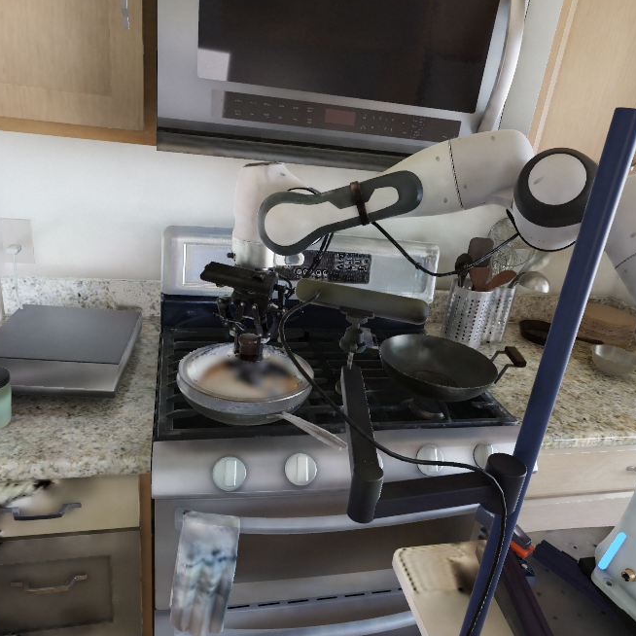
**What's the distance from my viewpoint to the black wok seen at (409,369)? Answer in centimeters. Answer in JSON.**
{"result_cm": 127.3}

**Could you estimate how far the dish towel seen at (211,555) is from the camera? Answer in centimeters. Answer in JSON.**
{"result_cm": 89.7}

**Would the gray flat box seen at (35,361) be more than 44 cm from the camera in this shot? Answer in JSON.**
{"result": true}

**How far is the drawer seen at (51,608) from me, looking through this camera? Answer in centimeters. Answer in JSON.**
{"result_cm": 102.0}

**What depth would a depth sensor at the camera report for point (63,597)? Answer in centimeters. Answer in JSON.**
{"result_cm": 101.7}

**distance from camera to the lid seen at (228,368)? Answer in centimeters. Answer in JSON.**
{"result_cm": 97.7}

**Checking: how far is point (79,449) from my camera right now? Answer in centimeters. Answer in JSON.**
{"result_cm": 91.0}

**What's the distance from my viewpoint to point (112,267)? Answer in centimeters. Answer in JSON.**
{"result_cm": 142.4}

